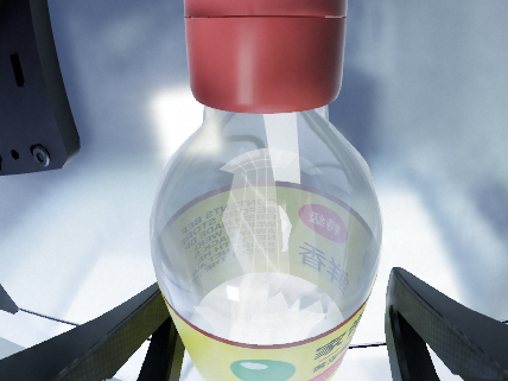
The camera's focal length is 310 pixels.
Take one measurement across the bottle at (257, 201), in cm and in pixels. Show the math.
True size ≈ 4.6 cm
Opposite edges: (153, 201), (378, 201)
Size in pixels = 378 − 153 = 225 px
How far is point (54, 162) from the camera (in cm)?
10.7
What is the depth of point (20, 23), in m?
0.08
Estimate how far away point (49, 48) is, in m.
0.09
